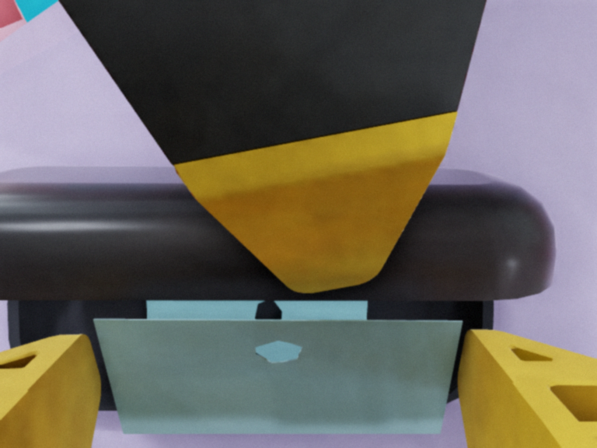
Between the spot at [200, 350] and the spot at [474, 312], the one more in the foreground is the spot at [200, 350].
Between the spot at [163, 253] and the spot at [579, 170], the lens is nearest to the spot at [163, 253].
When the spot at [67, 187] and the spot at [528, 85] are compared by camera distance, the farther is the spot at [528, 85].
